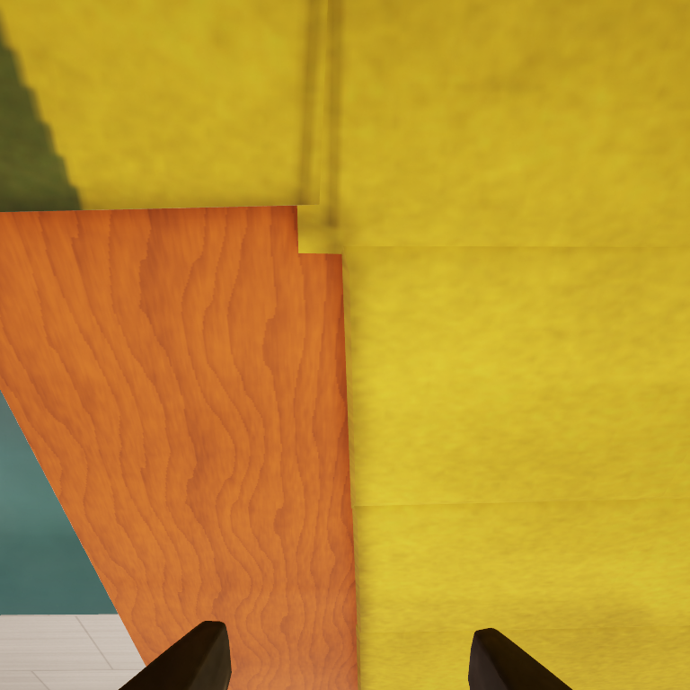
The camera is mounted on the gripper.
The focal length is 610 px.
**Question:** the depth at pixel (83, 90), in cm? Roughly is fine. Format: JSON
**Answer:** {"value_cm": 8}

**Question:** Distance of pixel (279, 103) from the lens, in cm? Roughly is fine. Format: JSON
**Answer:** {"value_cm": 8}

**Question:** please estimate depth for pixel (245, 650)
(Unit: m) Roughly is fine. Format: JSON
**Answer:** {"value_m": 0.22}

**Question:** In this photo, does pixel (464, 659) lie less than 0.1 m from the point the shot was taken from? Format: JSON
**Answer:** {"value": false}

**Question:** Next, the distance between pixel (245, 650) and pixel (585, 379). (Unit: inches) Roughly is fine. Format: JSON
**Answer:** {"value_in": 7}

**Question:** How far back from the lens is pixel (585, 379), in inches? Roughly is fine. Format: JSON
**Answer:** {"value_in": 5}

